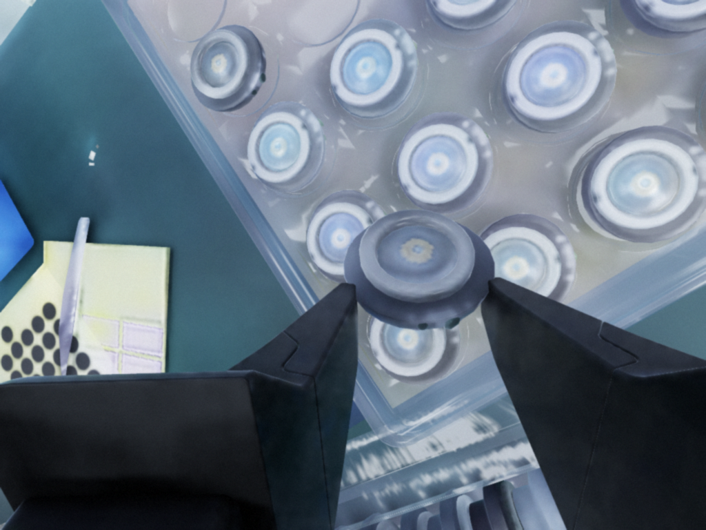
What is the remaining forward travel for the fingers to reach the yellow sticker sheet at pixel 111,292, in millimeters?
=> 133 millimeters.
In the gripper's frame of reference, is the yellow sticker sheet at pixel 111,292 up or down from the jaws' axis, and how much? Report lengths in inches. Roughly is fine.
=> Down 3 inches.
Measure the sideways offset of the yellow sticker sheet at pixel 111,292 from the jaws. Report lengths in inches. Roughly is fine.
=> Left 7 inches.
